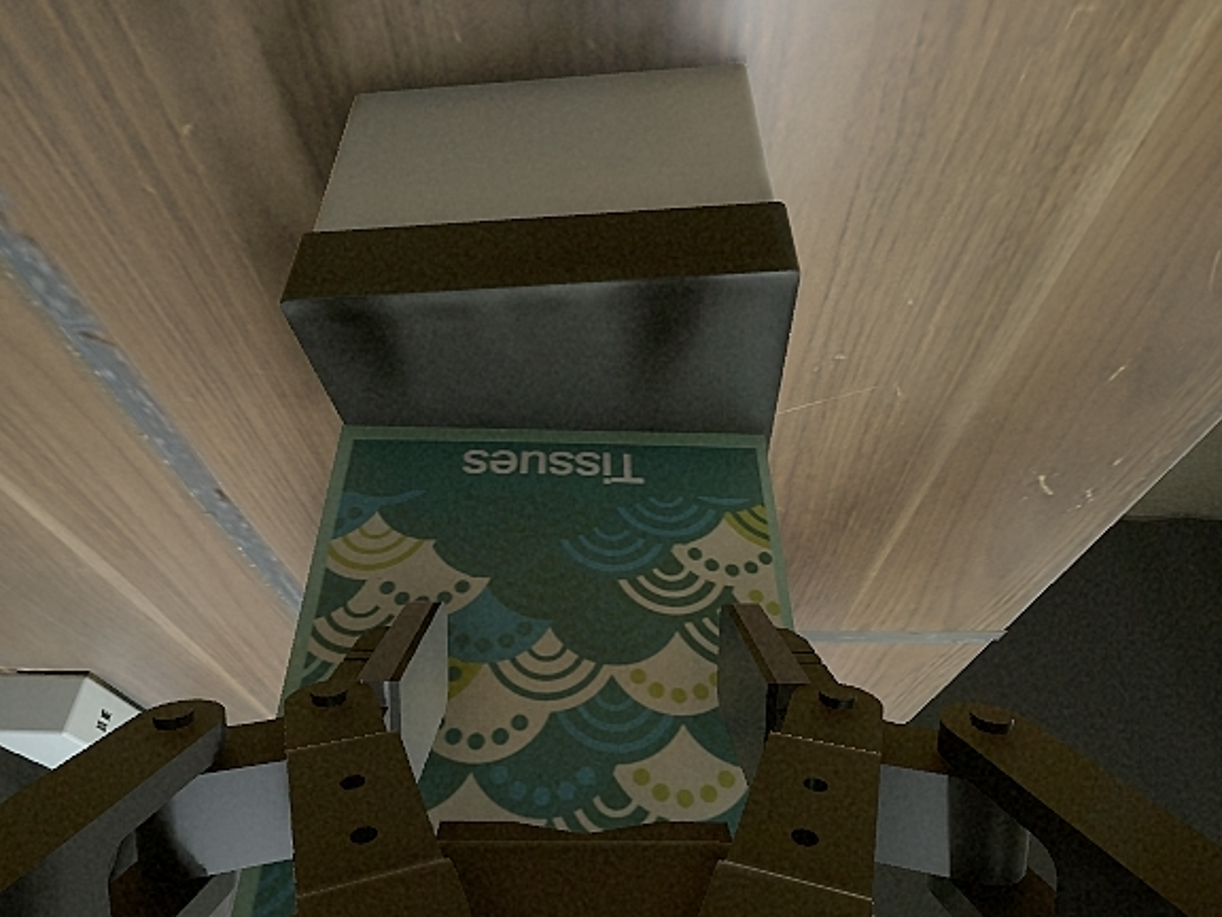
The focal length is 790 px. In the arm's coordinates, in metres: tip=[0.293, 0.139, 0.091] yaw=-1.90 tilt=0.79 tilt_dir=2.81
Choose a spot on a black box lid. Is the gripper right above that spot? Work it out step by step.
Black box lid: at (684, 340)
Spot straight below the gripper: (584, 376)
Error right in the picture ≈ 0.023 m
Error up in the picture ≈ 0.013 m
Picture right, in the arm's axes = (cos(yaw), sin(yaw)) = (cos(-1.90), sin(-1.90)) = (-0.323, -0.946)
Picture up, in the arm's axes = (-sin(yaw), cos(yaw)) = (0.946, -0.323)
Move = error right · picture right + error up · picture up = 0.023 · (-0.323, -0.946) + 0.013 · (0.946, -0.323) = (0.005, -0.026) m
Target = tip + move = (0.293, 0.139) + (0.005, -0.026) = (0.298, 0.113) m
Distance to move = √(0.005² + (-0.026)²) = 0.026 m
Lined up (within 0.02 m)? 0.026 ≥ 0.02, so no
